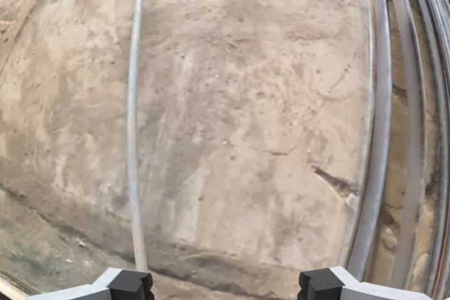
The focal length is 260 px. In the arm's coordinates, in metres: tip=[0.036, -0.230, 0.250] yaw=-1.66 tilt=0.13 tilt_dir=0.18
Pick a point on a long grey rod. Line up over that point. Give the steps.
Long grey rod: pixel (135, 27)
Going straight down, the gripper lands at: (231, 219)
Error right in the image ≈ -0.117 m
Error up in the image ≈ 0.227 m
Image right, in the arm's axes = (cos(yaw), sin(yaw)) = (cos(-1.66), sin(-1.66)) = (-0.089, -0.996)
Image up, in the arm's axes = (-sin(yaw), cos(yaw)) = (0.996, -0.089)
Move = error right * image right + error up * image up = -0.117 * (-0.089, -0.996) + 0.227 * (0.996, -0.089) = (0.237, 0.096) m
Goal = tip + move = (0.036, -0.230) + (0.237, 0.096) = (0.273, -0.134) m
Distance to move = sqrt(0.237^2 + 0.096^2) = 0.256 m
Already lined up (within 0.02 m)? 0.256 >= 0.02, so no
